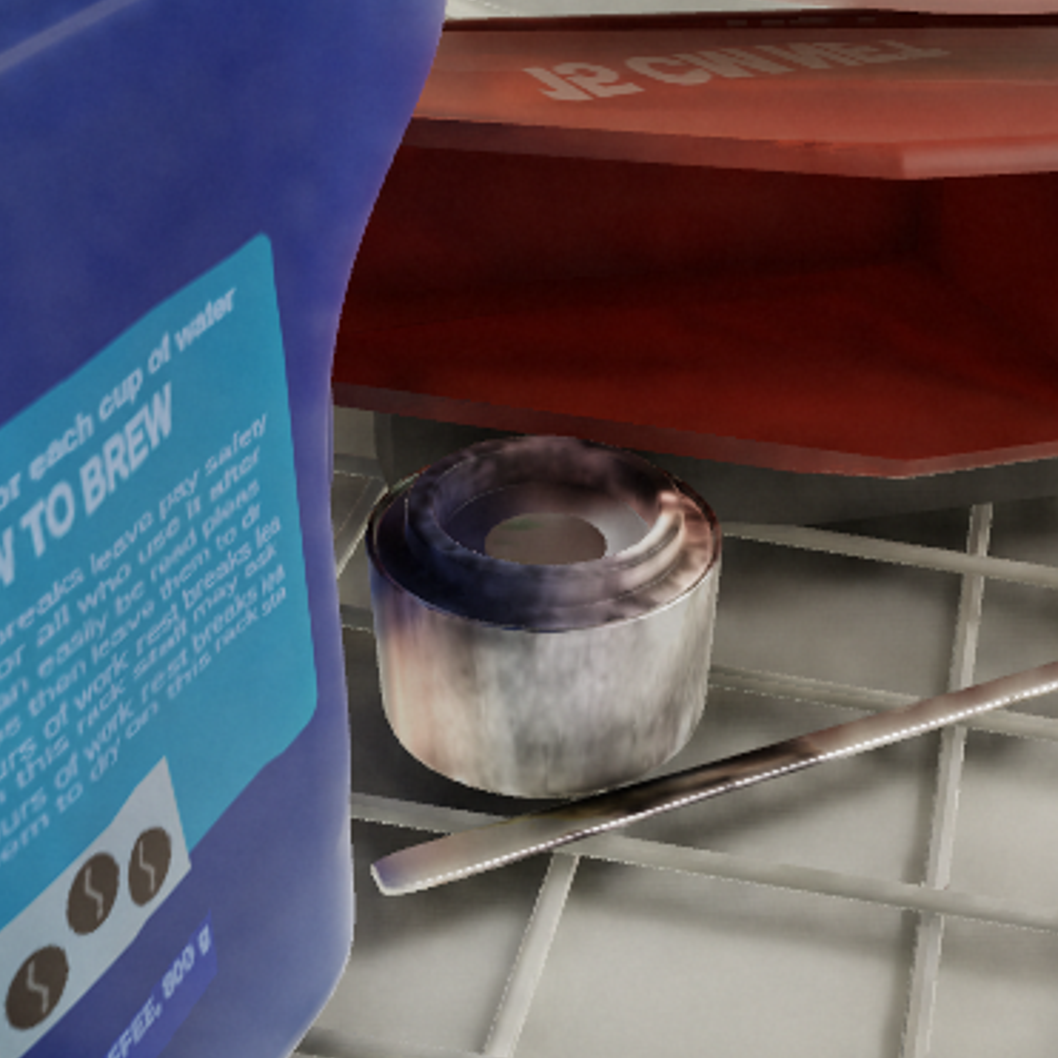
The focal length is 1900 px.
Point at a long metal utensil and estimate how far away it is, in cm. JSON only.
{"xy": [905, 720], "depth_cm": 24.6}
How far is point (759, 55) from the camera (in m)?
0.269
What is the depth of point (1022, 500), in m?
0.305
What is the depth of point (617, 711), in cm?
22.0
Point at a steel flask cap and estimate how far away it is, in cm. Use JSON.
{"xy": [543, 688], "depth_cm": 21.5}
